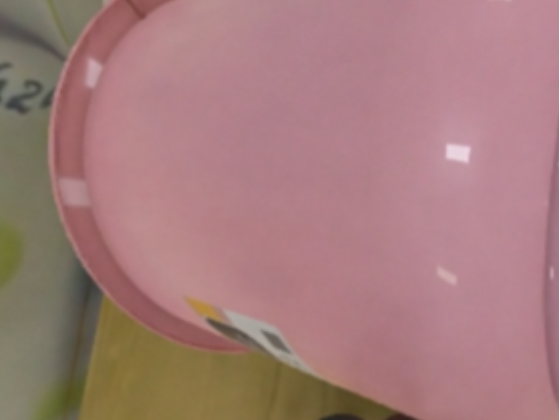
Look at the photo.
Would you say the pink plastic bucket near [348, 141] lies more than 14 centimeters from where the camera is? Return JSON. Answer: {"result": false}
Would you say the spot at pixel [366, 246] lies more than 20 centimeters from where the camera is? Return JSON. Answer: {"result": false}
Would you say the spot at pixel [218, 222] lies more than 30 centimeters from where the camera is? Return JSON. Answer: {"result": false}
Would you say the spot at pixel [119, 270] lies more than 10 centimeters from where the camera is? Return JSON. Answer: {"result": true}
